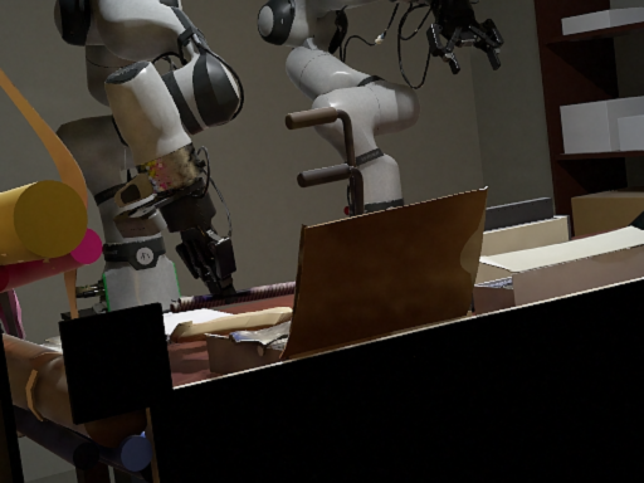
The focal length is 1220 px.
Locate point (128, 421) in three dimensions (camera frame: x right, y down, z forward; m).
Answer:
(-0.213, 0.199, 1.349)

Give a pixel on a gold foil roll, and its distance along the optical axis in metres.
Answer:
(32, 211), 1.310 metres

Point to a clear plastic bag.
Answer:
[252,337]

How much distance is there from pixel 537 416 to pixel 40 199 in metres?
0.72

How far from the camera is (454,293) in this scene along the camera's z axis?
1643mm

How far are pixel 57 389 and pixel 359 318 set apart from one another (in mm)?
398

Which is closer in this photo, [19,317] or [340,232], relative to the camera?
[340,232]

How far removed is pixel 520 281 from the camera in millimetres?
1750

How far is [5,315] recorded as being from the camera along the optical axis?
68.28 inches

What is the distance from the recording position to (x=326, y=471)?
1466mm

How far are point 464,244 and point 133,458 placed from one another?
0.54m

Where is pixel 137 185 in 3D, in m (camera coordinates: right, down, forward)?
(-0.261, -0.079, 1.734)

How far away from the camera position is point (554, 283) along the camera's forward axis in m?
1.78

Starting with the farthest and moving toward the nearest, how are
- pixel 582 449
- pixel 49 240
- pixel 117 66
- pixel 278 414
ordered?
pixel 117 66, pixel 582 449, pixel 278 414, pixel 49 240

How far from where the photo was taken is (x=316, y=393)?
145.6 centimetres

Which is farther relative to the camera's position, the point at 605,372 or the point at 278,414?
the point at 605,372

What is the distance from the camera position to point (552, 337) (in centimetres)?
163.9

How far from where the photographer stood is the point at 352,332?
5.193 ft

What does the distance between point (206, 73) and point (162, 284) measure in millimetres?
710

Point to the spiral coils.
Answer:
(242, 294)
